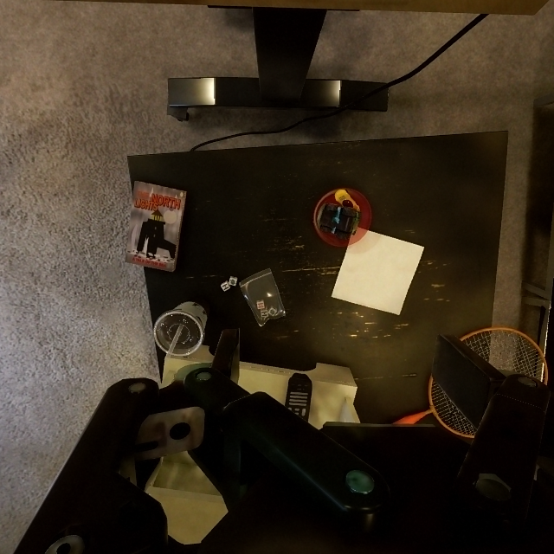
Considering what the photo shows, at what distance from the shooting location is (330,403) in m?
0.78

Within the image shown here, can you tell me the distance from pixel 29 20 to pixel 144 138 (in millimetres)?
439

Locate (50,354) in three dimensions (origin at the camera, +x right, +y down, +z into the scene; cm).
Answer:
(-79.4, 27.2, 124.5)

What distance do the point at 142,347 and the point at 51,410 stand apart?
42.3 centimetres

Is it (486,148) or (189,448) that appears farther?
(486,148)

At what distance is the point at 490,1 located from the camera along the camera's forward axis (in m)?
0.42

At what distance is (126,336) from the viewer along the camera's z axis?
48.79 inches

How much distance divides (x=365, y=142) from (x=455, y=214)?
0.835 feet

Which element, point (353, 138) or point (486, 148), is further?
point (353, 138)

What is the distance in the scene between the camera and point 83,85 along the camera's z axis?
106.4cm

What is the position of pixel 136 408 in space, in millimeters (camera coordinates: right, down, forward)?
(-37, 34, 93)

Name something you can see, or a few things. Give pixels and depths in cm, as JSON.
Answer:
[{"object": "small clear bag", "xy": [263, 296], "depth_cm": 79.4}, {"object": "orange badminton racket", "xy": [415, 418], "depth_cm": 86.9}, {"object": "power cord", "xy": [422, 67], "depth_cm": 54.1}, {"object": "toy car", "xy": [344, 228], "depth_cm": 72.5}, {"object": "white paper", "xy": [380, 279], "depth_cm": 80.6}]

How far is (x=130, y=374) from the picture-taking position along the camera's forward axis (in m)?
1.27

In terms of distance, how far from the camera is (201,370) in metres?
0.11

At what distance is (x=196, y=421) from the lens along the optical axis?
4.06 inches

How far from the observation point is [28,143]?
1093 millimetres

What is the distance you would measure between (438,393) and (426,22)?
1065 millimetres

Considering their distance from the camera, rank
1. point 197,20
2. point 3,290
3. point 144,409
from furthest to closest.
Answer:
1. point 3,290
2. point 197,20
3. point 144,409
